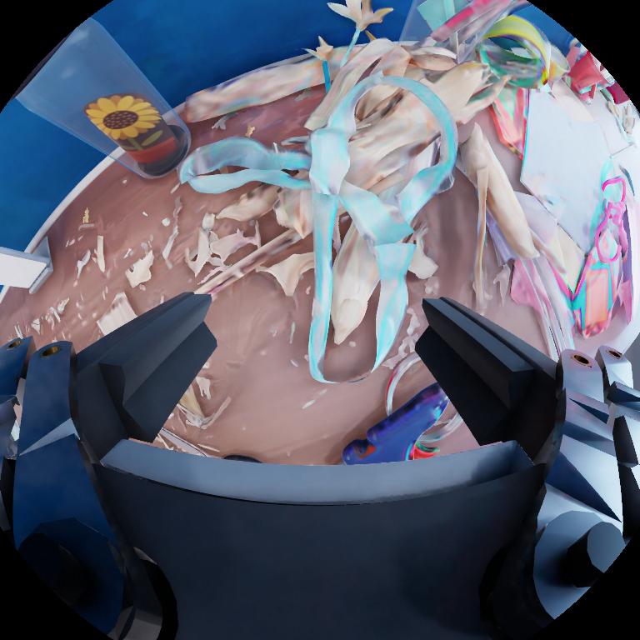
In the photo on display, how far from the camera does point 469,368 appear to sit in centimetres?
6.6

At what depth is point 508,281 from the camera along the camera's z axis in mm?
200

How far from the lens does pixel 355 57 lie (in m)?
0.12

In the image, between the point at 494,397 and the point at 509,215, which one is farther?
the point at 509,215

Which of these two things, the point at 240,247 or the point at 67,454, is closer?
the point at 67,454

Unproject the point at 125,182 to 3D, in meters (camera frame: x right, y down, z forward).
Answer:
(-0.188, -0.133, 0.180)

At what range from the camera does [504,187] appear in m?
0.16

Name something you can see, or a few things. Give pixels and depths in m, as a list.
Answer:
- husk scrap (286, 277): 0.195 m
- cream folded strip (490, 186): 0.168 m
- light blue ribbon (371, 217): 0.152 m

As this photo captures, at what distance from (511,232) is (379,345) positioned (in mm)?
147

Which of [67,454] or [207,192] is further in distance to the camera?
[207,192]

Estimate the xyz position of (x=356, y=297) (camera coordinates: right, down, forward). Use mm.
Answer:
(26, -16, 184)

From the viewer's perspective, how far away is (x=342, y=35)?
0.484 ft

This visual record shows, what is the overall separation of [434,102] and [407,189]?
0.236 ft

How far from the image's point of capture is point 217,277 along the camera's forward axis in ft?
0.62

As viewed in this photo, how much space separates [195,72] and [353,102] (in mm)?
157

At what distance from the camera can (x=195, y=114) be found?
5.94 inches

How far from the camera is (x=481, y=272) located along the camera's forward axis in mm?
182

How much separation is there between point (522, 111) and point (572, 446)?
1.164 ft
